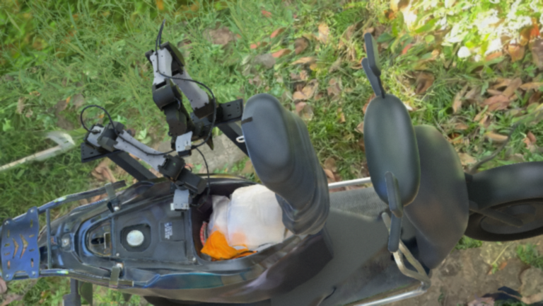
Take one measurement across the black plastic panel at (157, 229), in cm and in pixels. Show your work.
Real span ~ 28.3 cm
Edges: (111, 231), (189, 228)
Span in the image = sqrt((189 - 111)**2 + (231 - 228)**2) = 78 px
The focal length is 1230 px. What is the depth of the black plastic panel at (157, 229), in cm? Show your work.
Depth = focal length * real span / span in the image = 1230 * 28.3 / 78 = 446.3 cm
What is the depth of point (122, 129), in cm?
421.1
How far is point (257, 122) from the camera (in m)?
3.761
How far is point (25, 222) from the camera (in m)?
4.462
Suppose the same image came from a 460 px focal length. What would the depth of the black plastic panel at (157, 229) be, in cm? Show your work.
Depth = focal length * real span / span in the image = 460 * 28.3 / 78 = 166.9 cm
